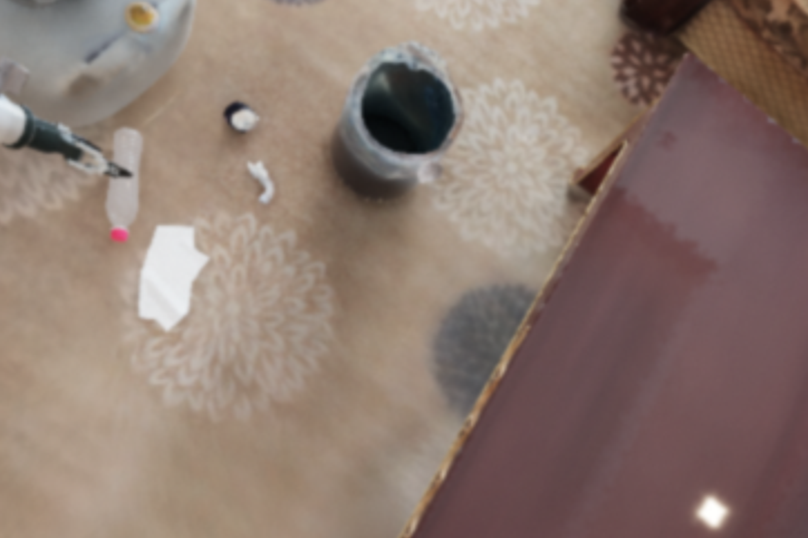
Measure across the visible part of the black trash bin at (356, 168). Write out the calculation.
Actual size ≈ 19.4 cm
Opposite edges: (330, 144), (401, 197)
Apparent size = √((401 - 330)² + (197 - 144)²) = 89 px
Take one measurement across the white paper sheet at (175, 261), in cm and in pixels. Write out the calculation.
Actual size ≈ 20.7 cm
Opposite edges: (155, 318), (188, 227)
Apparent size = √((188 - 155)² + (318 - 227)²) = 97 px
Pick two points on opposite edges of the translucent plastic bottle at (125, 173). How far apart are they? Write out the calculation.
Actual size ≈ 20.8 cm
Opposite edges: (119, 227), (131, 129)
Apparent size = √((131 - 119)² + (227 - 129)²) = 99 px
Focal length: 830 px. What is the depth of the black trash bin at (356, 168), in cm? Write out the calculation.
Depth = focal length × actual size / apparent size = 830 × 19.4 / 89 = 180.9 cm
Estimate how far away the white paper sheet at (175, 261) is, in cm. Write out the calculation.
Depth = focal length × actual size / apparent size = 830 × 20.7 / 97 = 177.1 cm
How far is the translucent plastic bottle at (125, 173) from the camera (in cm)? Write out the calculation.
Depth = focal length × actual size / apparent size = 830 × 20.8 / 99 = 174.4 cm
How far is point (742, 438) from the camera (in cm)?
154.9
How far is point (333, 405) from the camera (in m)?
1.825
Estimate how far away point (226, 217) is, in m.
1.813
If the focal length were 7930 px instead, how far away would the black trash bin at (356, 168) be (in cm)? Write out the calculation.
Depth = focal length × actual size / apparent size = 7930 × 19.4 / 89 = 1728.6 cm
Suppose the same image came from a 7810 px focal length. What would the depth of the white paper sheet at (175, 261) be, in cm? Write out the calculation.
Depth = focal length × actual size / apparent size = 7810 × 20.7 / 97 = 1666.7 cm
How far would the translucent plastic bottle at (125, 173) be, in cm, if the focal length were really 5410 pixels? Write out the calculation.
Depth = focal length × actual size / apparent size = 5410 × 20.8 / 99 = 1136.6 cm
